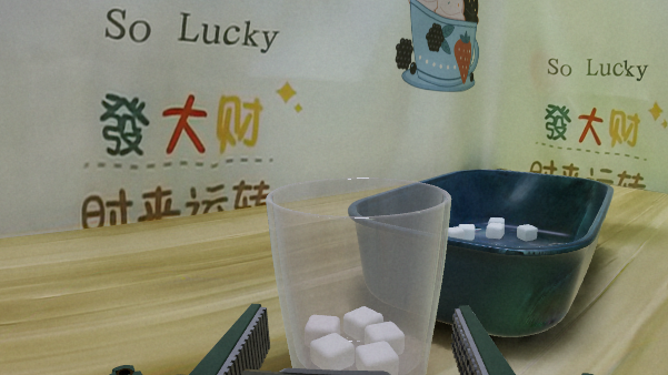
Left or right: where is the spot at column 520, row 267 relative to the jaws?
Right.
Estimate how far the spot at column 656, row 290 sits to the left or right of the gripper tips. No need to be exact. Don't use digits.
Right by twenty-two centimetres.
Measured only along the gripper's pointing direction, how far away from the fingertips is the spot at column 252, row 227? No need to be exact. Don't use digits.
Twenty-five centimetres.
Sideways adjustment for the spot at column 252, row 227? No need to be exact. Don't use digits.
Left by thirteen centimetres.
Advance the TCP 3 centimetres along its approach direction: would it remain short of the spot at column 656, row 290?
Yes.
